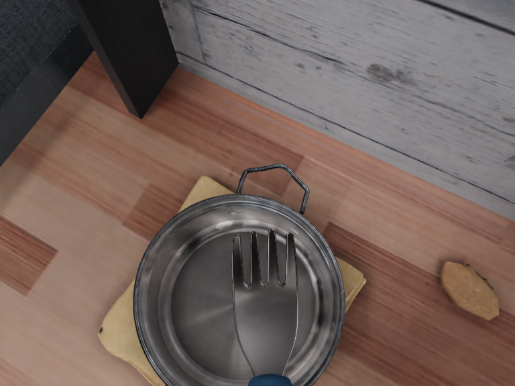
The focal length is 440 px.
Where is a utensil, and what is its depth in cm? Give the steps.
Position in the image: (257, 309)
Edge pixels: (233, 309), (298, 307)
Size in the image = sqrt((298 - 233)^2 + (309 - 307)^2) = 65 px
Actual size: about 2.4 cm
Distance = focal length * actual size / size in the image = 440 * 2.4 / 65 = 16.2 cm
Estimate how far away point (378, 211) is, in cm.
25.5
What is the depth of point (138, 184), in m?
0.27
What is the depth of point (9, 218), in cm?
26.3
